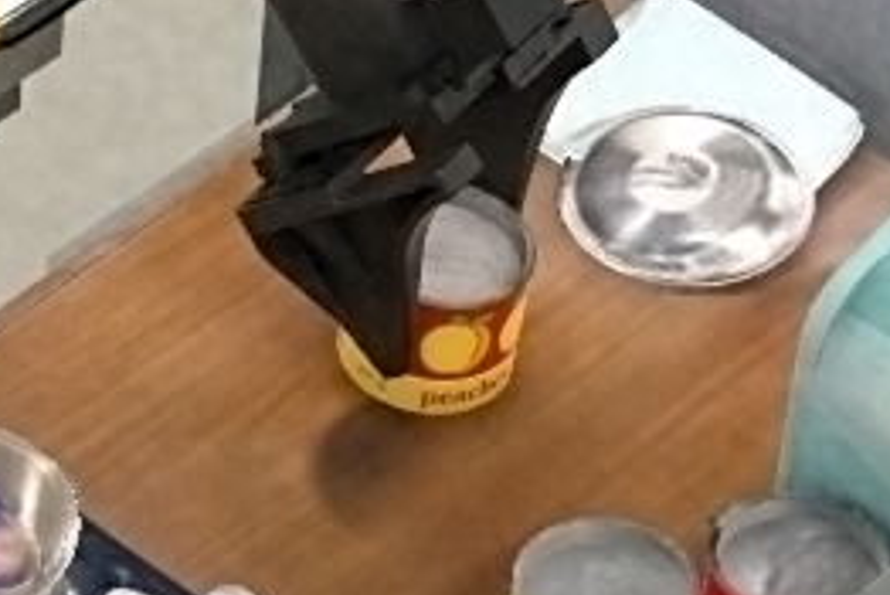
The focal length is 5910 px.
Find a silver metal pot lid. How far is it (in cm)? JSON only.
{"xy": [670, 192], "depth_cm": 218.8}
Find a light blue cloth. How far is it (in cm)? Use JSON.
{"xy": [704, 69], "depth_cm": 224.0}
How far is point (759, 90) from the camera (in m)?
2.232
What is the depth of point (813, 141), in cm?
221.6
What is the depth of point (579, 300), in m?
2.159
